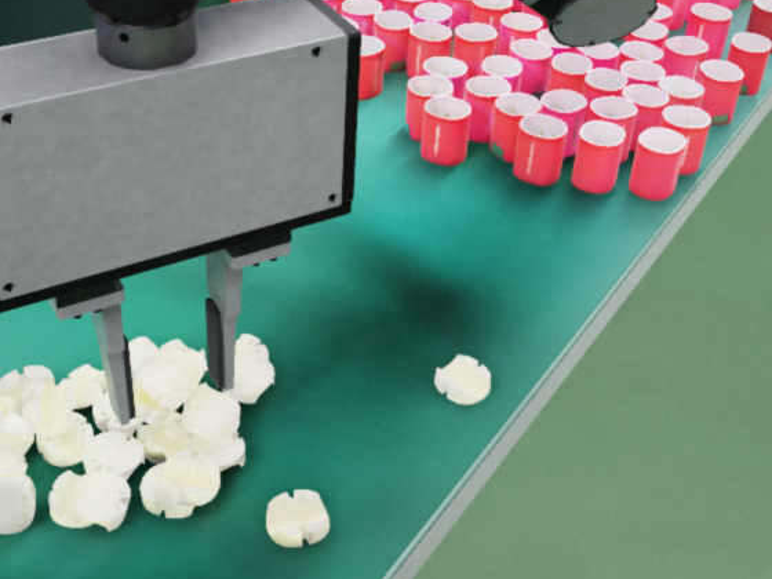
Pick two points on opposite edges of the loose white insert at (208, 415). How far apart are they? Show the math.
True size ≈ 2.7 cm
Edge pixels: (186, 406), (238, 428)
Size in pixels = √((238 - 186)² + (428 - 406)²) = 56 px
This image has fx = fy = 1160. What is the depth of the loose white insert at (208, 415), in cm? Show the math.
Distance = focal length × true size / size in pixels = 1160 × 2.7 / 56 = 55.9 cm
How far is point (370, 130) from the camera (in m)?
0.79
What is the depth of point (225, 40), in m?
0.42
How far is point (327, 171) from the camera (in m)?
0.46
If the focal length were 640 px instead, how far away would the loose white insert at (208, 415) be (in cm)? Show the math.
Distance = focal length × true size / size in pixels = 640 × 2.7 / 56 = 30.9 cm
